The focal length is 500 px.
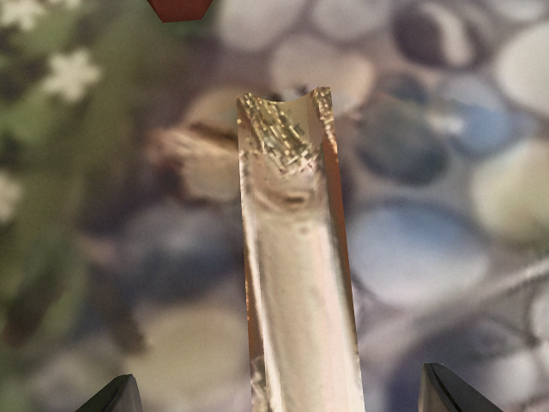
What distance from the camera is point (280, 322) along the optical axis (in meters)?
0.17

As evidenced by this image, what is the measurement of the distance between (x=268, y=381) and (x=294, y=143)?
0.09 m

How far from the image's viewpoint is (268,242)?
179 millimetres

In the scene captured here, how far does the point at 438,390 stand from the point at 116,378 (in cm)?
5.7

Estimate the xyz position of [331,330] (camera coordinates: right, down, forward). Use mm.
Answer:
(19, 42, 169)

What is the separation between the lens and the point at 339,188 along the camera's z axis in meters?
0.18

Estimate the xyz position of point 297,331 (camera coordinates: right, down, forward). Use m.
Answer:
(0.008, 0.044, 0.175)

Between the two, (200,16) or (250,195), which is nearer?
(250,195)

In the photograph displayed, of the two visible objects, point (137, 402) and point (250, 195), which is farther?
point (250, 195)

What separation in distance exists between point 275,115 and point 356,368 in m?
0.10

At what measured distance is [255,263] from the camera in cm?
17.2

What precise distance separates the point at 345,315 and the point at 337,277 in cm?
1.3

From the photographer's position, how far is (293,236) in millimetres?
184

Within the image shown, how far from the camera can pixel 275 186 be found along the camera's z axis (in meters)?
0.19

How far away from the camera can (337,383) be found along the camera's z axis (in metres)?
0.16

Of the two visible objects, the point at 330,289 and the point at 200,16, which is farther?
the point at 200,16

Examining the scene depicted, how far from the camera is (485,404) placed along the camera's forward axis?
3.00 inches

